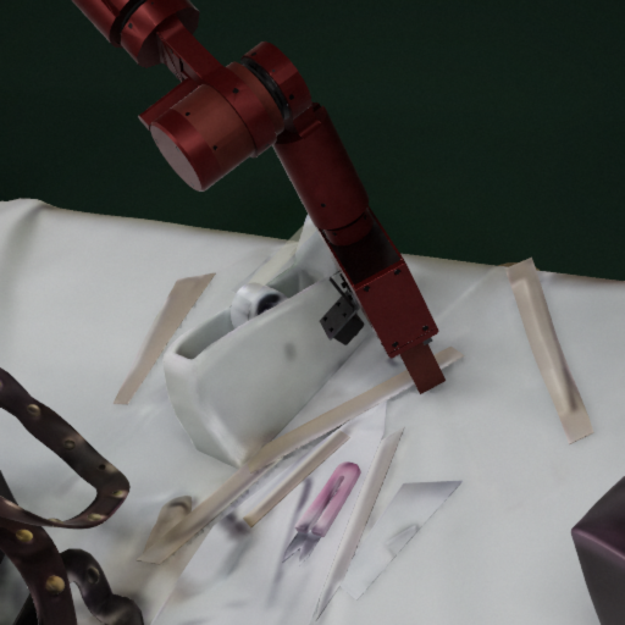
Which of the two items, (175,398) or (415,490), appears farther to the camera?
(175,398)

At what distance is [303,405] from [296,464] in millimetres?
66

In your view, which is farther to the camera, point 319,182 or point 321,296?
point 321,296

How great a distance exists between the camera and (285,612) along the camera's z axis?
1133mm

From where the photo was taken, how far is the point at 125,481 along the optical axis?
116.2 cm

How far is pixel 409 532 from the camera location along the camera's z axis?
3.748 ft

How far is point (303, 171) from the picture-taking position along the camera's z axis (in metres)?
1.113

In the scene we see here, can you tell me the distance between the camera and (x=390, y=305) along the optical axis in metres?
1.136

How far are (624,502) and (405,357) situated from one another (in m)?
0.304

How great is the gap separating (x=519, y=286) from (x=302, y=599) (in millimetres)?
334

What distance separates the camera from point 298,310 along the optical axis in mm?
1280

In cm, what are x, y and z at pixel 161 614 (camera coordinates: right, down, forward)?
(-11.5, 23.1, 118.1)

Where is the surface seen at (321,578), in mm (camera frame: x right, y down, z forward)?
(7, 196, 1143)

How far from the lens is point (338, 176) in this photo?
1.122m

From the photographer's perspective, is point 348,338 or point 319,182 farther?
point 348,338

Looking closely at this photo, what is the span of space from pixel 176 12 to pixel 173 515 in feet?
1.350

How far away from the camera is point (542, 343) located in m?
1.232
